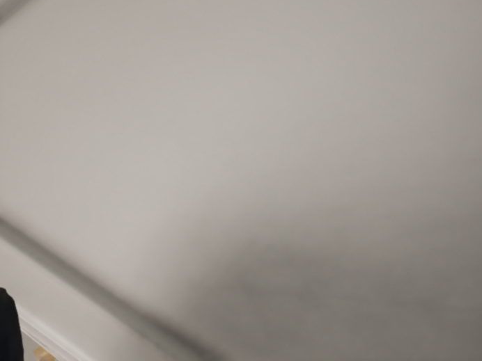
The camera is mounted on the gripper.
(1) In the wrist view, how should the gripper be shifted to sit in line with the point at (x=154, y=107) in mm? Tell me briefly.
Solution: Jog 35 millimetres to the left and 16 millimetres up.
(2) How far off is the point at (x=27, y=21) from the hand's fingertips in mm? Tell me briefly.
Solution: Close to 144 millimetres.
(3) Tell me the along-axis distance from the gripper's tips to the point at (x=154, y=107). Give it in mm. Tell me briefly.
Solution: 80 millimetres more.
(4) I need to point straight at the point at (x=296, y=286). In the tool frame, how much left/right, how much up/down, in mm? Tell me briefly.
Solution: Move 9 millimetres to the right and 21 millimetres down.
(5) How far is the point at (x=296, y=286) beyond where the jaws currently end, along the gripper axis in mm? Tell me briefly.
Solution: Roughly 32 millimetres ahead of the tips.
